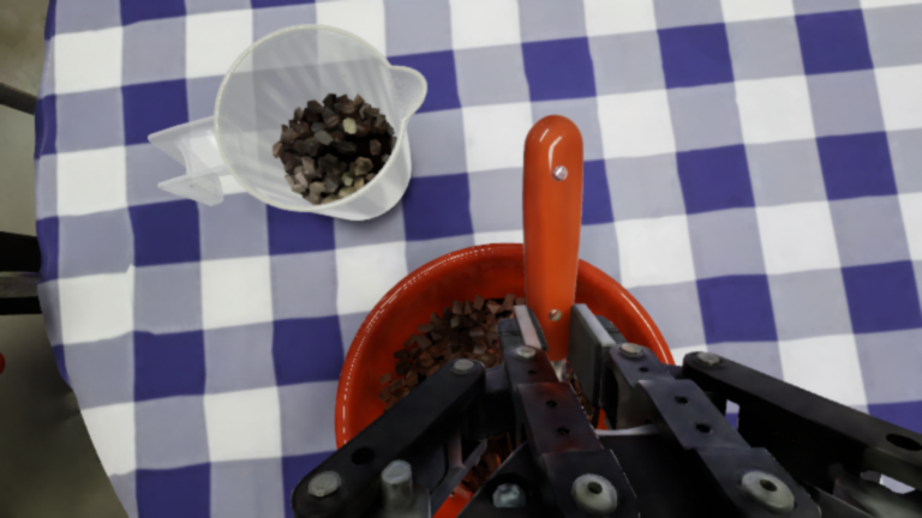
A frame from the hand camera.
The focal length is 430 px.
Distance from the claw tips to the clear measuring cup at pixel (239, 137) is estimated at 6 inches.
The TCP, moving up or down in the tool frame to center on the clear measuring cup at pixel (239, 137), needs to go 3 inches up.
